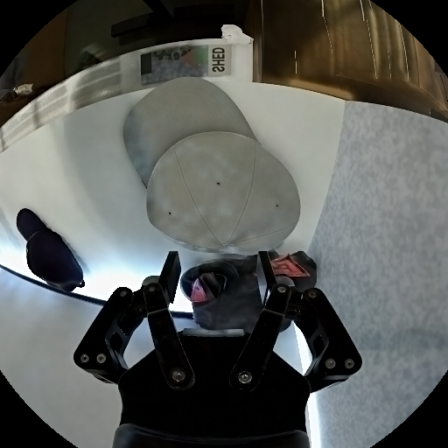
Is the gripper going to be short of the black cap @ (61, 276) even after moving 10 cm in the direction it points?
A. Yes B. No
B
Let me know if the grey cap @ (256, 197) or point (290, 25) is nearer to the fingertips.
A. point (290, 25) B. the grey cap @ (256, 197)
B
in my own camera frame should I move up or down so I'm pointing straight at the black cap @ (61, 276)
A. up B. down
B
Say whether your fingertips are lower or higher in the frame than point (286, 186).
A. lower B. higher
A
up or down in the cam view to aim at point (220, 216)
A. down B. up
B
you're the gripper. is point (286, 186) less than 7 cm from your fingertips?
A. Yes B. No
B
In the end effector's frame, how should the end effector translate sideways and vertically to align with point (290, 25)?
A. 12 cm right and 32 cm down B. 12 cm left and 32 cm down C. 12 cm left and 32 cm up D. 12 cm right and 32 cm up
D
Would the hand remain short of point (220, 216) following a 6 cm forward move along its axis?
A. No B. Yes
A
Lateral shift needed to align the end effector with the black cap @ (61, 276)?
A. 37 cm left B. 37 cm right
A
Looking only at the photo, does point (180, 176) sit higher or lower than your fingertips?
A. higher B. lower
A
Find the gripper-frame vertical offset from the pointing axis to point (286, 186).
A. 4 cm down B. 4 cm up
B
